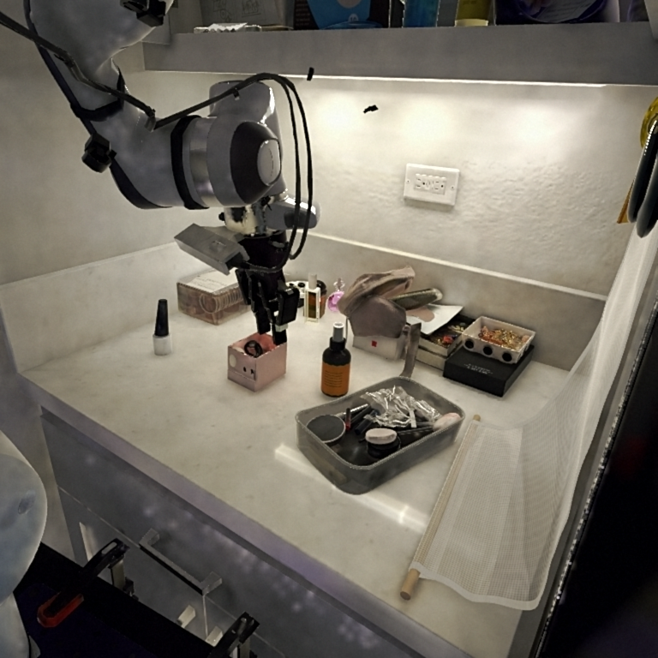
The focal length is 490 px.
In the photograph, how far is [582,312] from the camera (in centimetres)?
88.6

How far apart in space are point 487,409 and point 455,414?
12.3 centimetres

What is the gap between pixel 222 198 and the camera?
0.537m

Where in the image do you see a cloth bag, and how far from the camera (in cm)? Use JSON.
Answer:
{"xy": [375, 290], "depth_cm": 89.7}

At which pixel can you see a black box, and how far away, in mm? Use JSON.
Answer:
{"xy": [469, 367], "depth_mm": 863}

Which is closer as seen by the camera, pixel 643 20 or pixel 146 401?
pixel 643 20

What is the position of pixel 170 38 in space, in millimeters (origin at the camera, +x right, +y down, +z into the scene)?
(-273, -499, 840)

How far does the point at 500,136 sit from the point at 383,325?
0.401 meters

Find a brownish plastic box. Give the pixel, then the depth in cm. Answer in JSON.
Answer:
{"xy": [212, 307], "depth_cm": 101.9}

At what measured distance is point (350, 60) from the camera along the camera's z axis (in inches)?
26.64

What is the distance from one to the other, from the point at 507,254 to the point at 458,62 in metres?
0.436

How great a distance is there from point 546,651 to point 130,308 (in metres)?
0.909

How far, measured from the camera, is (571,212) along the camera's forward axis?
34.00 inches

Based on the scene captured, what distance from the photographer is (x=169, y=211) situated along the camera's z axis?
102.7 cm

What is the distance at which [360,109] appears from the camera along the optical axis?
101.7 cm

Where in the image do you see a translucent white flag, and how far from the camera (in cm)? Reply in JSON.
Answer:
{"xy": [476, 505], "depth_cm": 60.5}

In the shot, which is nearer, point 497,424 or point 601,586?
point 601,586

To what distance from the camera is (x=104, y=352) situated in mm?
916

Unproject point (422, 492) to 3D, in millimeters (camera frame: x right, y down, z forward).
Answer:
(120, 209, 628)

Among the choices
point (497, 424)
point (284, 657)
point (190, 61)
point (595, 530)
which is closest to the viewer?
point (595, 530)

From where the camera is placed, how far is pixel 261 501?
60.0 centimetres
